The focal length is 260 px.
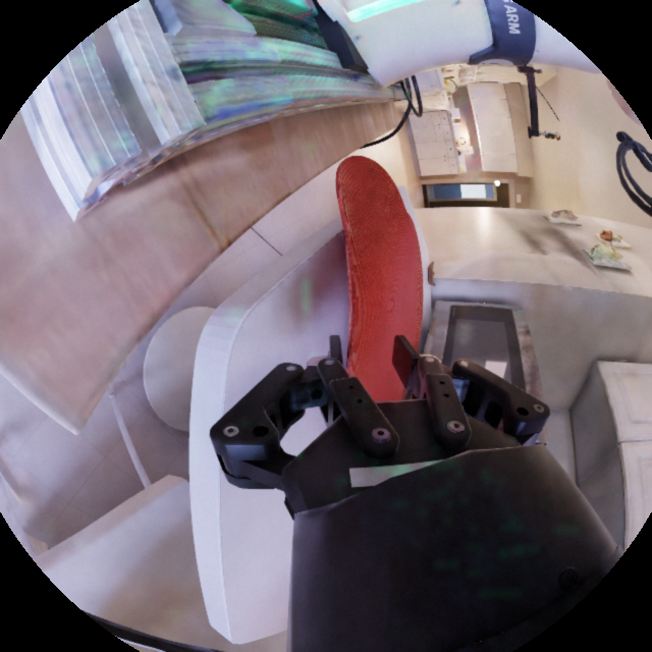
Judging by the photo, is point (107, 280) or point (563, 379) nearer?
point (107, 280)

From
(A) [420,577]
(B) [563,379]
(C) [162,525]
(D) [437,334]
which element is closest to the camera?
(A) [420,577]

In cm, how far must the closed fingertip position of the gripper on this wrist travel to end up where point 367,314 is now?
10.3

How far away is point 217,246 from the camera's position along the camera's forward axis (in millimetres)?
105

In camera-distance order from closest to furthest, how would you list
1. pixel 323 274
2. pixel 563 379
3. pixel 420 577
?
pixel 420 577
pixel 323 274
pixel 563 379

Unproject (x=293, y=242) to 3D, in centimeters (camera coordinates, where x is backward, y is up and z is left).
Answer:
(-131.4, 43.9, 17.0)

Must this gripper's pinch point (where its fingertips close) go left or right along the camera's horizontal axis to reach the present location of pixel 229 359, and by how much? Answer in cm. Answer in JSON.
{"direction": "left", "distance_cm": 7.5}

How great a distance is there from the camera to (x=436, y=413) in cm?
8.0

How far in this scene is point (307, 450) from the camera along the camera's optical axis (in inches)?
2.89

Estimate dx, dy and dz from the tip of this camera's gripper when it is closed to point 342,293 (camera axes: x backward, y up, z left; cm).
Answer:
(-5.4, 4.4, 1.2)

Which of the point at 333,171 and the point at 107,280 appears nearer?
the point at 107,280

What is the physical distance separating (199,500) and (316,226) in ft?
5.046

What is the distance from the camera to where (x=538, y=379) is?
399 millimetres

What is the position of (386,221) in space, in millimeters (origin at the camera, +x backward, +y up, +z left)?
(-311, 135, -79)

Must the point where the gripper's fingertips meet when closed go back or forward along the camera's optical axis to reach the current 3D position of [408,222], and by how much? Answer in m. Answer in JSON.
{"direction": "forward", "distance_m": 0.224}

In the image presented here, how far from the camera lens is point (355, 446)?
0.073 metres

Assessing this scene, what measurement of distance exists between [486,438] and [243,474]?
85 millimetres

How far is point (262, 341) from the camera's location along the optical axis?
14.3 centimetres

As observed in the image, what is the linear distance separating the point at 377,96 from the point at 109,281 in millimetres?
256

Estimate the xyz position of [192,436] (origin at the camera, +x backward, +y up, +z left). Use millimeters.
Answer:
(-131, -66, 80)

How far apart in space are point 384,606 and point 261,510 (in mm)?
168

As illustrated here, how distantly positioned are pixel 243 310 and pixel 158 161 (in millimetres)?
88

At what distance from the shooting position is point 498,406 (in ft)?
0.346

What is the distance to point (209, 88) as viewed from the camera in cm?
4.8

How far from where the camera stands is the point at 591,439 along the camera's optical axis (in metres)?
0.487

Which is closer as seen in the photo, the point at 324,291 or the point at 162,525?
the point at 324,291

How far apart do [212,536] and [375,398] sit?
24.9cm
